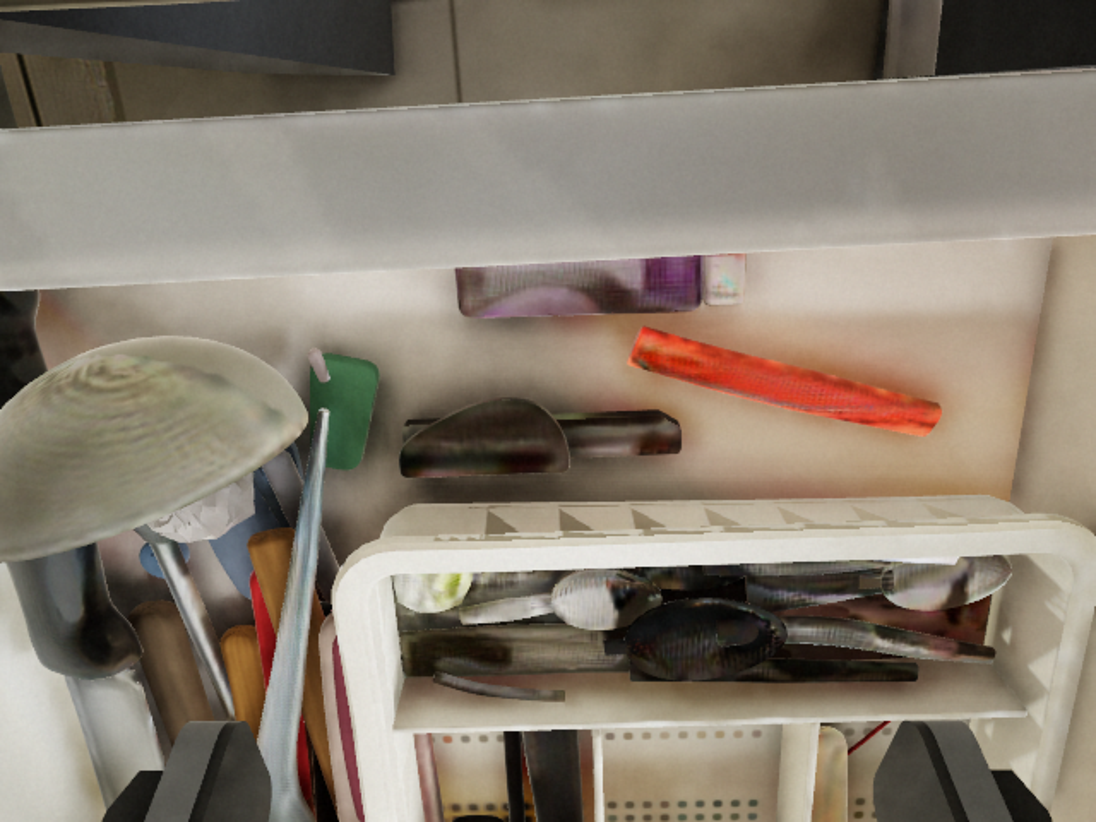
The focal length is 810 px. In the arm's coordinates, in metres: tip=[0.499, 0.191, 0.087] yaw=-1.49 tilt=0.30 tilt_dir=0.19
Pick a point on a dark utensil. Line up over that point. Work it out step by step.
Dark utensil: at (509, 447)
Going straight down, the gripper lands at: (574, 394)
Gap right in the picture ≈ -0.018 m
Gap up in the picture ≈ -0.011 m
Picture right, in the arm's axes = (cos(yaw), sin(yaw)) = (cos(-1.49), sin(-1.49)) = (0.081, -0.997)
Picture up, in the arm's axes = (-sin(yaw), cos(yaw)) = (0.997, 0.081)
Move = gap right × picture right + gap up × picture up = -0.018 × (0.081, -0.997) + (-0.011) × (0.997, 0.081) = (-0.012, 0.017) m
Target = tip + move = (0.499, 0.191) + (-0.012, 0.017) = (0.487, 0.208) m
Distance to move = √((-0.012)² + 0.017²) = 0.021 m
Lined up to begin with (within 0.02 m)? 0.021 ≥ 0.02, so no
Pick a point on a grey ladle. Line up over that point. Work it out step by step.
Grey ladle: at (194, 413)
Going straight down, the gripper lands at: (574, 394)
Gap right in the picture ≈ -0.083 m
Gap up in the picture ≈ 0.017 m, after correcting for the viewing angle (in raw pixels, the point is below the landing spot)
Picture right, in the arm's axes = (cos(yaw), sin(yaw)) = (cos(-1.49), sin(-1.49)) = (0.081, -0.997)
Picture up, in the arm's axes = (-sin(yaw), cos(yaw)) = (0.997, 0.081)
Move = gap right × picture right + gap up × picture up = -0.083 × (0.081, -0.997) + 0.017 × (0.997, 0.081) = (0.010, 0.084) m
Target = tip + move = (0.499, 0.191) + (0.010, 0.084) = (0.509, 0.275) m
Distance to move = √(0.010² + 0.084²) = 0.085 m
Lined up to begin with (within 0.02 m)? 0.085 ≥ 0.02, so no
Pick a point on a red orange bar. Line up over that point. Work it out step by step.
Red orange bar: at (732, 369)
Going straight down, the gripper lands at: (574, 394)
Gap right in the picture ≈ 0.044 m
Gap up in the picture ≈ 0.010 m
Picture right, in the arm's axes = (cos(yaw), sin(yaw)) = (cos(-1.49), sin(-1.49)) = (0.081, -0.997)
Picture up, in the arm's axes = (-sin(yaw), cos(yaw)) = (0.997, 0.081)
Move = gap right × picture right + gap up × picture up = 0.044 × (0.081, -0.997) + 0.010 × (0.997, 0.081) = (0.014, -0.043) m
Target = tip + move = (0.499, 0.191) + (0.014, -0.043) = (0.513, 0.148) m
Distance to move = √(0.014² + (-0.043)²) = 0.045 m
Lined up to begin with (within 0.02 m)? 0.045 ≥ 0.02, so no
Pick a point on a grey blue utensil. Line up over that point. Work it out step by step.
Grey blue utensil: at (281, 773)
Going straight down, the gripper lands at: (574, 394)
Gap right in the picture ≈ -0.093 m
Gap up in the picture ≈ -0.123 m
Picture right, in the arm's axes = (cos(yaw), sin(yaw)) = (cos(-1.49), sin(-1.49)) = (0.081, -0.997)
Picture up, in the arm's axes = (-sin(yaw), cos(yaw)) = (0.997, 0.081)
Move = gap right × picture right + gap up × picture up = -0.093 × (0.081, -0.997) + (-0.123) × (0.997, 0.081) = (-0.130, 0.083) m
Target = tip + move = (0.499, 0.191) + (-0.130, 0.083) = (0.369, 0.274) m
Distance to move = √((-0.130)² + 0.083²) = 0.154 m
Lined up to begin with (within 0.02 m)? 0.154 ≥ 0.02, so no
